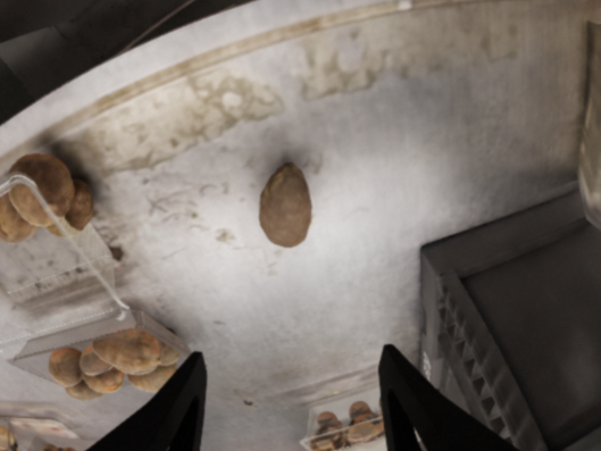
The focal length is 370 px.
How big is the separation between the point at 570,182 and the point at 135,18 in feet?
2.565

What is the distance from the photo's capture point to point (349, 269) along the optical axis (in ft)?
1.022

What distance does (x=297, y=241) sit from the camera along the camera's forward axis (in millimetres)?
239

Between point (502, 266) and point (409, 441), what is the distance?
0.226 m

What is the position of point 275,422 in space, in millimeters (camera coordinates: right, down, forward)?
(-34, 278, 474)

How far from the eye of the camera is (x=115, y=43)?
2.111 ft

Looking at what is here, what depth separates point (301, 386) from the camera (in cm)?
42.0

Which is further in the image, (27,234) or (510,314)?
(510,314)

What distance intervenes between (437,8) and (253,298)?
26.4 centimetres

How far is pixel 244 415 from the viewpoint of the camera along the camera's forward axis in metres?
0.447

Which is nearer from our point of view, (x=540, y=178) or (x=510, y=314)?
(x=510, y=314)

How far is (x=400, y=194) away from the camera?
0.274 metres

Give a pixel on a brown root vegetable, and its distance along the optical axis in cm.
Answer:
(285, 201), 21.7 cm

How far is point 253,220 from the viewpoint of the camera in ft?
0.872

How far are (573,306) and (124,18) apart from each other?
0.844 metres

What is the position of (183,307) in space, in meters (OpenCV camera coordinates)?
(-0.102, 0.071, 0.307)

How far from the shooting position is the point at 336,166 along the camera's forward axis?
25.1cm

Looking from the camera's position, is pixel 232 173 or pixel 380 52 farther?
pixel 232 173
